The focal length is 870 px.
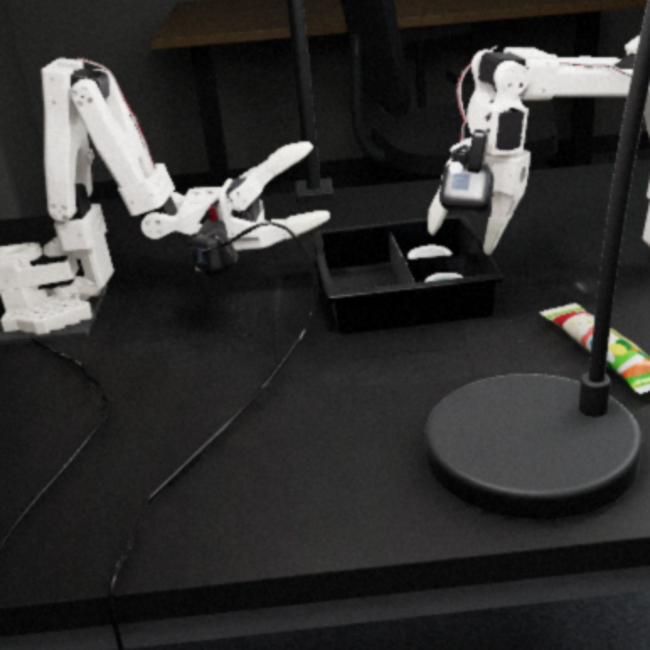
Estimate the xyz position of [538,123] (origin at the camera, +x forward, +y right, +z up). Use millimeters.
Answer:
(2386, 582, 549)

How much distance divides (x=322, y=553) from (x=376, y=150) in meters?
1.928

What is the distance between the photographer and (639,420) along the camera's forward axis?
0.681 metres

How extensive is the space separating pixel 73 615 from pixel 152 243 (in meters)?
0.609

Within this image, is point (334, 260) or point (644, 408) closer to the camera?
point (644, 408)

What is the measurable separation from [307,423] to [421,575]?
188mm

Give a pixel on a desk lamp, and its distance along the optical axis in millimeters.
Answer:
[472,442], 639 millimeters

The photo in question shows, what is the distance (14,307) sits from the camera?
91.6cm

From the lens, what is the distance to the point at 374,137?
2.484 m

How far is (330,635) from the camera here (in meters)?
1.452

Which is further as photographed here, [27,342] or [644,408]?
[27,342]

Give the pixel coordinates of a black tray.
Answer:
[369,285]

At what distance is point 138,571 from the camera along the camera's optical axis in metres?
0.583

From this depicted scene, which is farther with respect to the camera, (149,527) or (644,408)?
(644,408)

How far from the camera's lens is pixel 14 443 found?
73.4 cm

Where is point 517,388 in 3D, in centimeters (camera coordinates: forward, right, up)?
(69.7, 15.5, -5.1)

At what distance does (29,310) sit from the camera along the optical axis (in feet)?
2.990

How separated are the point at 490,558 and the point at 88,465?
1.068 ft

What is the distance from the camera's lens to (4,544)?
618 mm

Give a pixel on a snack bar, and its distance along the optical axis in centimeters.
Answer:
[623,356], 72.4 centimeters
